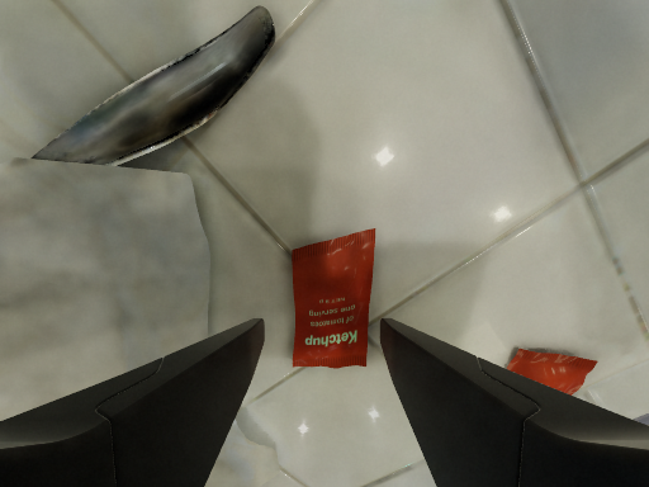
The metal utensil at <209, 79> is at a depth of 6.4 cm.
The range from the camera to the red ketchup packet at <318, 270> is 8.1 cm.
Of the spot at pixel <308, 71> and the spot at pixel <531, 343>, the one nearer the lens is the spot at pixel <308, 71>.
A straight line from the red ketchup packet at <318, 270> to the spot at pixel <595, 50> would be 12.2 cm long.
